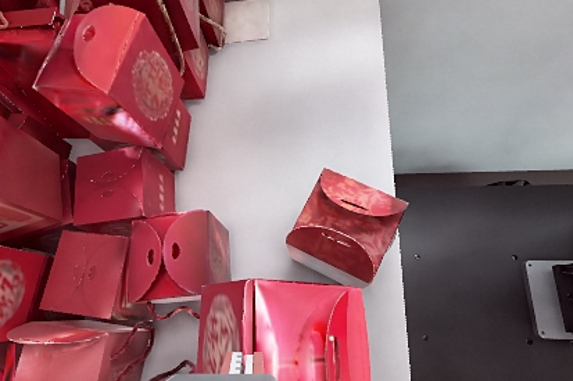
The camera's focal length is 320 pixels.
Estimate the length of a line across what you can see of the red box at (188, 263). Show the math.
Real size ≈ 11.6 cm
Edge pixels: (129, 266), (230, 262)
Apparent size = √((230 − 129)² + (266 − 262)²) = 101 px
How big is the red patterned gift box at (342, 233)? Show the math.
Real size ≈ 11.3 cm
Edge pixels: (322, 274), (367, 185)
Apparent size = √((367 − 322)² + (274 − 185)²) = 100 px
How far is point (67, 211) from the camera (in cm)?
36.5
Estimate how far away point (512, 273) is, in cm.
74.9
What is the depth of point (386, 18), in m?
0.56
